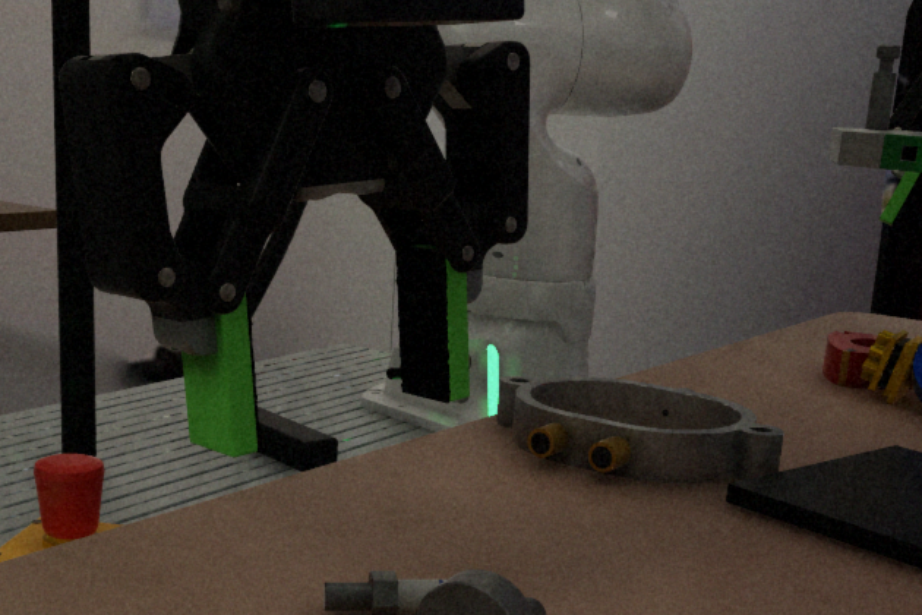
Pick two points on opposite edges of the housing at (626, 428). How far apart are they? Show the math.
True size ≈ 15.7 cm
Edge pixels: (497, 411), (781, 450)
Apparent size = √((781 - 497)² + (450 - 411)²) = 287 px
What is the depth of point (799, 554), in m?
0.55
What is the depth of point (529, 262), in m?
1.13
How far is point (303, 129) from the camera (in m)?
0.34
